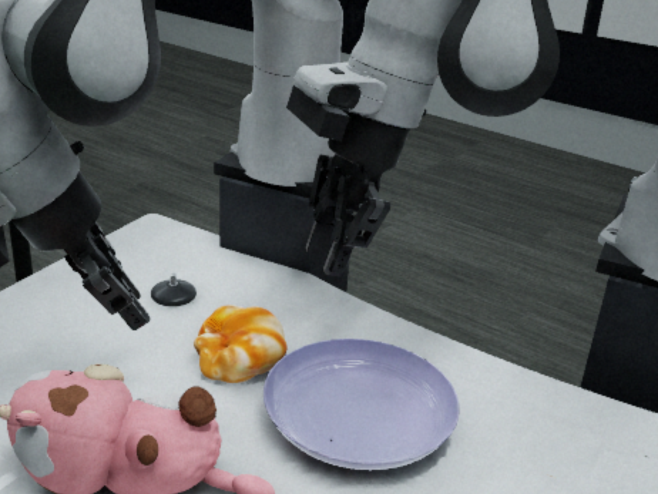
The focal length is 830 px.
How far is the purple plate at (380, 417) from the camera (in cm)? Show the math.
True size ≈ 19.5 cm
Edges: (265, 404), (458, 404)
Size in pixels = 458 - 265 = 193 px
Depth = focal length * true size / size in pixels = 830 * 19.5 / 193 = 83.9 cm
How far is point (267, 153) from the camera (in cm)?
107.0
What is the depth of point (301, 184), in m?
1.07
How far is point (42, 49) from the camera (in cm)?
59.9
